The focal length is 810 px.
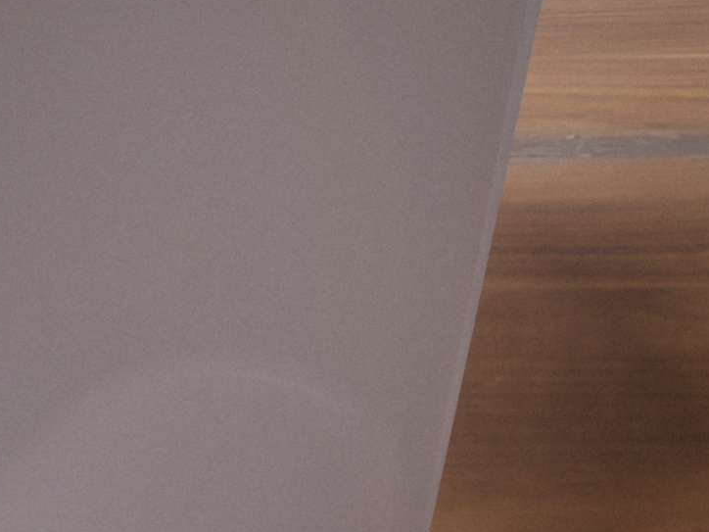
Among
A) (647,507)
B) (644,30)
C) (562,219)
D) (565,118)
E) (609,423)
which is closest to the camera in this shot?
(647,507)

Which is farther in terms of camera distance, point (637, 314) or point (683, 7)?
point (683, 7)

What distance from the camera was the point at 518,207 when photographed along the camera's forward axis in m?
0.349

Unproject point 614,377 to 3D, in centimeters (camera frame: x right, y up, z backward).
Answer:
(9.0, -3.8, -28.1)

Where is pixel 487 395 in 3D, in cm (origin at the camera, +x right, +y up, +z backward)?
(4.5, -4.4, -27.6)

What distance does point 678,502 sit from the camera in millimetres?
246

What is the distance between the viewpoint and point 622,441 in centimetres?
26.2

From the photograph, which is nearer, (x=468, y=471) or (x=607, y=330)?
(x=468, y=471)

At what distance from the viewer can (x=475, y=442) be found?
0.263 meters

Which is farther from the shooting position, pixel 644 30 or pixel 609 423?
pixel 644 30

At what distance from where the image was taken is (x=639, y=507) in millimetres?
245

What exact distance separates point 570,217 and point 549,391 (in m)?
0.095

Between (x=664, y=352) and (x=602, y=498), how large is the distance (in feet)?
0.220

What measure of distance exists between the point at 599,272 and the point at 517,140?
93mm

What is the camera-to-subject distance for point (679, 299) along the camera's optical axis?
1.008 ft

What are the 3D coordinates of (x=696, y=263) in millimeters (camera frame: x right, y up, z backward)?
(135, 1, -322)

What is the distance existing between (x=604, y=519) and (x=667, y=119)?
227mm

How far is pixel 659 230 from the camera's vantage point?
0.336 metres

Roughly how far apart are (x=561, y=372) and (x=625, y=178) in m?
0.120

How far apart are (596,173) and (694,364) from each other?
111mm

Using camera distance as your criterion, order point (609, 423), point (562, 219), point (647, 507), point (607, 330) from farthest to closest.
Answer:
1. point (562, 219)
2. point (607, 330)
3. point (609, 423)
4. point (647, 507)

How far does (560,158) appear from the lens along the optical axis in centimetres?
37.4

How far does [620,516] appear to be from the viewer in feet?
0.796
